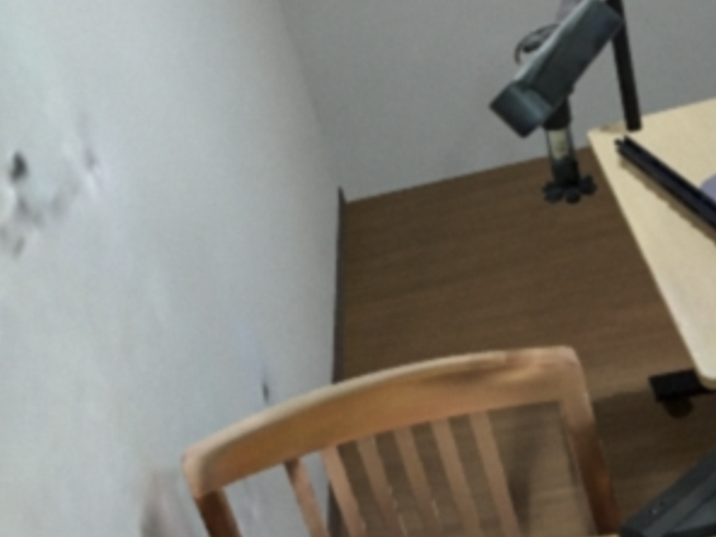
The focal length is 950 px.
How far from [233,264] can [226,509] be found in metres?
0.749

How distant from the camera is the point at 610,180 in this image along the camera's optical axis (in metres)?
1.658

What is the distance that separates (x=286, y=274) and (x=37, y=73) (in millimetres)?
1184

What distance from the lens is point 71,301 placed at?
107.4 centimetres

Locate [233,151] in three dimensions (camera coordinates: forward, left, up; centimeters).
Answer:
(202.9, 27.1, 25.3)

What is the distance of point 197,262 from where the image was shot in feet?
5.202

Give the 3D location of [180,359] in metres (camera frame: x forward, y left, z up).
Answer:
(1.392, 0.264, -0.134)

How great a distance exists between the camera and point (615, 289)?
104.07 inches

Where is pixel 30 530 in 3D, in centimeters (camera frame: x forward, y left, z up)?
(87.4, 30.9, -24.6)

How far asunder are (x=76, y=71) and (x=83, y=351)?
408mm

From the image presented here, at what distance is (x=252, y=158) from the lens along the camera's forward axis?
219.9cm

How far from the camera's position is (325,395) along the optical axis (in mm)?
1098

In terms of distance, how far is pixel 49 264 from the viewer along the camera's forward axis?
104.0 cm

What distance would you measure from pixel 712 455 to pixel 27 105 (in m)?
0.801

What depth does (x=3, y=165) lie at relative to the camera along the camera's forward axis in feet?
3.232

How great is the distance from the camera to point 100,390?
43.14 inches
